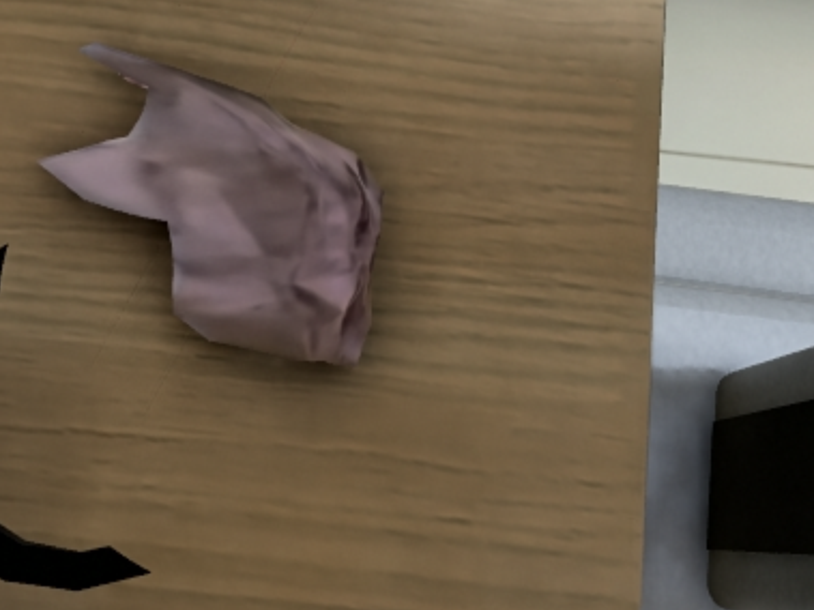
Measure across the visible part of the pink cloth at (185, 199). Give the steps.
Physical size ≈ 9.0 cm
Opposite edges: (62, 154), (373, 270)
Size in the image = √((373 − 62)² + (270 − 154)²) = 332 px
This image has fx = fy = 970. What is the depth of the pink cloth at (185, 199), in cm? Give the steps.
Depth = focal length × physical size / size in the image = 970 × 9.0 / 332 = 26.3 cm
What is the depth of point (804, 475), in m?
0.57
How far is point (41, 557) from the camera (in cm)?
1.7
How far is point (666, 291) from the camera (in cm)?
70.8
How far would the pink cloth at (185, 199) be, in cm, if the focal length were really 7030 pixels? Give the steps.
Depth = focal length × physical size / size in the image = 7030 × 9.0 / 332 = 190.6 cm
